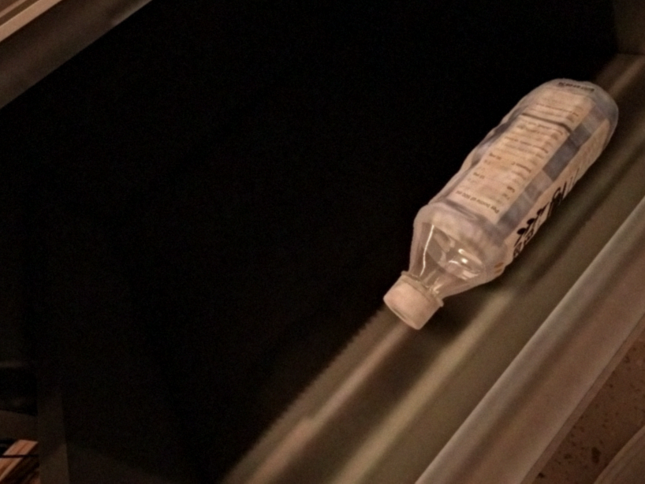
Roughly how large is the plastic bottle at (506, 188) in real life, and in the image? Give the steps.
Actual span ~ 17.3 cm
Edges: (421, 286), (597, 85)
Span in the image = sqrt((597 - 421)**2 + (286 - 85)**2) = 267 px
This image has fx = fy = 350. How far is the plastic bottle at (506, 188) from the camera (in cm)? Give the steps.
Distance from the camera = focal length * actual span / span in the image = 350 * 17.3 / 267 = 22.7 cm
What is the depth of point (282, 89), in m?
0.554
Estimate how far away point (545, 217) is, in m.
0.227
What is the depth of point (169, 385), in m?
0.297
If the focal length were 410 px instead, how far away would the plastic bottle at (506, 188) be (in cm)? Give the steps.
Distance from the camera = focal length * actual span / span in the image = 410 * 17.3 / 267 = 26.6 cm
